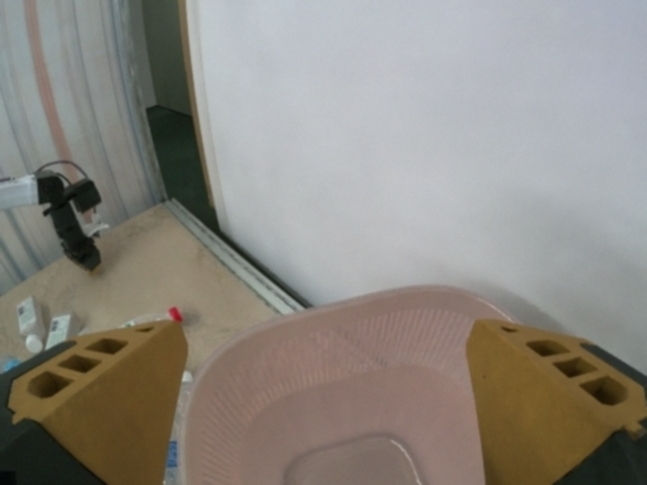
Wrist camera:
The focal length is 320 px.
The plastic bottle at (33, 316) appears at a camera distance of 0.493 m.
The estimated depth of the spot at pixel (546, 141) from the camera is 0.215 m.
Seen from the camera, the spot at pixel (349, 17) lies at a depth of 0.295 m.
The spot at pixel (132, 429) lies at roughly 0.061 m from the camera.
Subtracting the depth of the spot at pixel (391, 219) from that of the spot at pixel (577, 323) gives -0.146 m.
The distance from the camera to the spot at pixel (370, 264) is 0.466 m.
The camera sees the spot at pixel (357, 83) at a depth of 0.335 m.
